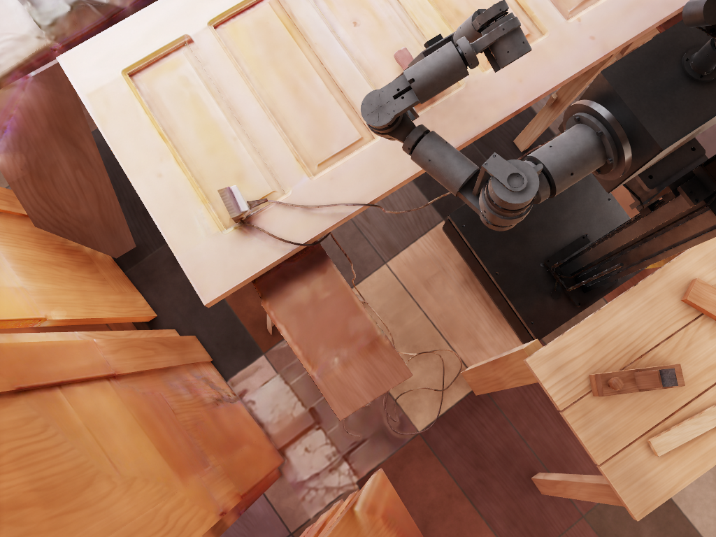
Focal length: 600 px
From where the camera stands, is pixel (550,466) or the lath at (686,428) closer? Going with the lath at (686,428).
Depth reading at the brown wooden board at (331,316)? I'd say 1.51 meters.
How far does the wooden hand plane at (646,375) lie from the point of view of this shot? The camera is 1.54 meters from the wooden hand plane at (646,375).
